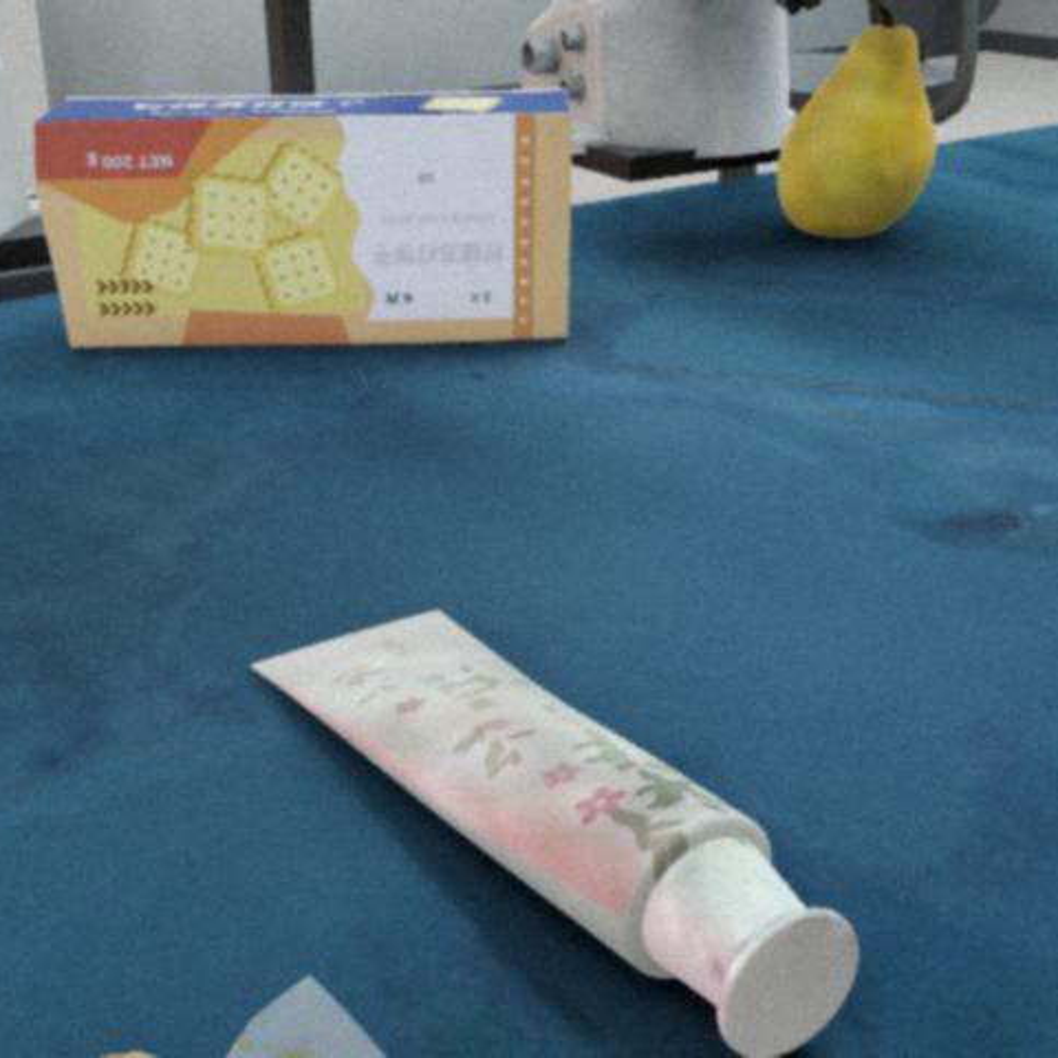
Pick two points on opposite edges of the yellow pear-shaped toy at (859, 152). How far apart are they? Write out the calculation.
Physical size: about 9.9 cm
Endpoints: (811, 233), (918, 55)
Apparent size = sqrt((918 - 811)^2 + (233 - 55)^2) = 208 px
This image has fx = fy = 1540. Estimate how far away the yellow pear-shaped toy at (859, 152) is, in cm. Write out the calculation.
Depth = focal length * physical size / apparent size = 1540 * 9.9 / 208 = 73.3 cm
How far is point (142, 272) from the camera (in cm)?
60.6
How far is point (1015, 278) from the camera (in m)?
0.717
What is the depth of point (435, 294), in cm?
61.5
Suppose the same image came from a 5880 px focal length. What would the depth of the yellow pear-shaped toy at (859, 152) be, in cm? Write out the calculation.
Depth = focal length * physical size / apparent size = 5880 * 9.9 / 208 = 279.9 cm
